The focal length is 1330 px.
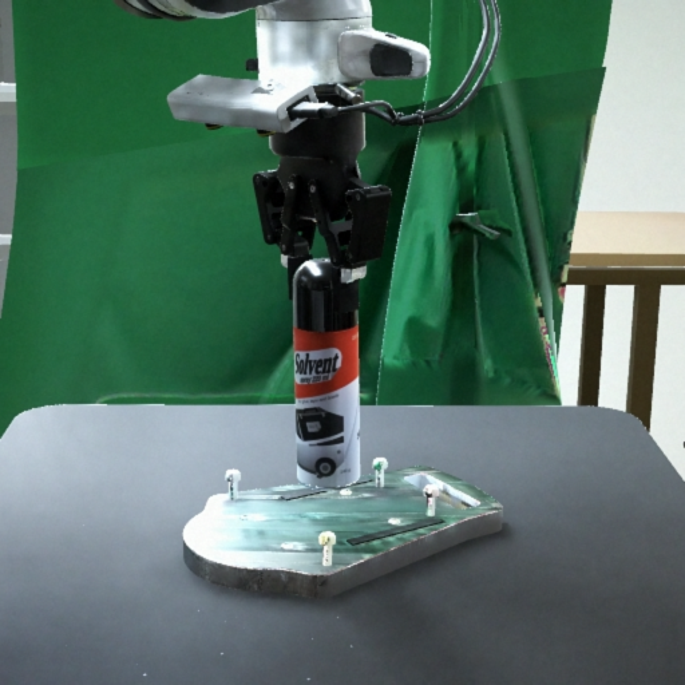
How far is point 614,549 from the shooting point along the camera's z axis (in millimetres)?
1135

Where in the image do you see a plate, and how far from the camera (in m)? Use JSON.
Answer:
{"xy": [335, 561], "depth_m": 1.057}

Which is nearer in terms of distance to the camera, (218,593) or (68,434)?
(218,593)

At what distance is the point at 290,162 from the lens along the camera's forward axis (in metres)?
1.048

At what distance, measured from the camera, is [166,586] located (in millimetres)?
1057

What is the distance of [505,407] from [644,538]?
1.203ft

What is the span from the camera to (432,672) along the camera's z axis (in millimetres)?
932

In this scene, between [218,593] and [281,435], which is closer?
[218,593]

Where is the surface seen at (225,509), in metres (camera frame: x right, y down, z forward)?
(-0.102, 0.145, 1.157)

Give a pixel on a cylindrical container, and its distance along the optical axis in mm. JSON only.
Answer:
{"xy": [336, 353], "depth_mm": 1059}

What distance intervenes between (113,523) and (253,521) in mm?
134

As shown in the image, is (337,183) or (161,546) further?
(161,546)

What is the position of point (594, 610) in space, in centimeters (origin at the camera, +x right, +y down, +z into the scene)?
(19.4, 20.7, 102.5)

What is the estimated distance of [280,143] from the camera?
1.011 meters

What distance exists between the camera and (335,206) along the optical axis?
3.352 ft

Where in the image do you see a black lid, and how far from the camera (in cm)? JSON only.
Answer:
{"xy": [309, 289], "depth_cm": 104.6}

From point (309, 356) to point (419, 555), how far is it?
0.639ft

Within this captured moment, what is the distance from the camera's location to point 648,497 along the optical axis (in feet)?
4.098

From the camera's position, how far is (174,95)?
995mm

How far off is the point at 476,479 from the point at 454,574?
0.704 ft
